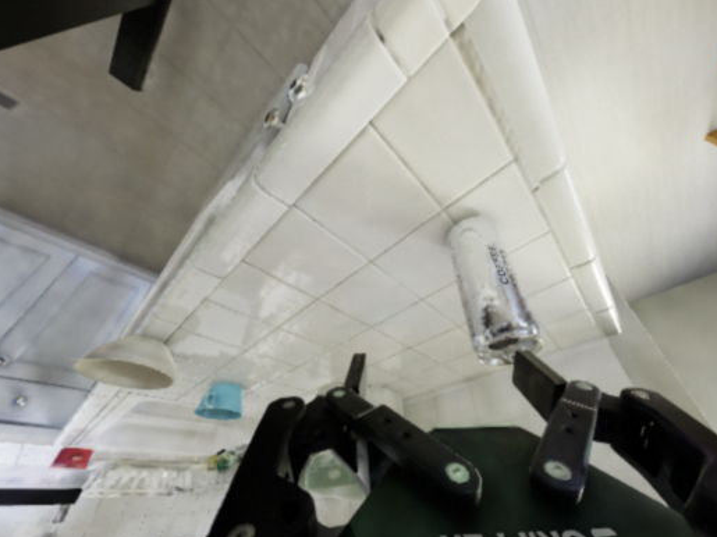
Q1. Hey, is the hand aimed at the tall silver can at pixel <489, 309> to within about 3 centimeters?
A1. No.

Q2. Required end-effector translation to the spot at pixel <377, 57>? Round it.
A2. Left 4 centimeters, up 19 centimeters, forward 8 centimeters.

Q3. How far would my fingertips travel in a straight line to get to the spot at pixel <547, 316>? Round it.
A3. 39 centimeters.

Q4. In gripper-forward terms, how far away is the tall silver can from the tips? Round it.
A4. 6 centimeters.

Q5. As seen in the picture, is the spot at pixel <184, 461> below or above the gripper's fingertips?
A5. Below.

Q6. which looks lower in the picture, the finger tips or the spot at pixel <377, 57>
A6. The finger tips.

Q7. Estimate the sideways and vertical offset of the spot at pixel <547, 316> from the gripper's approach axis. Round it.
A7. Right 25 centimeters, down 7 centimeters.

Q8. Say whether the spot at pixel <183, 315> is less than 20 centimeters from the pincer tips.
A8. No.

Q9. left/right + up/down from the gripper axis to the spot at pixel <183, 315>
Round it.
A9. Left 35 centimeters, down 5 centimeters.

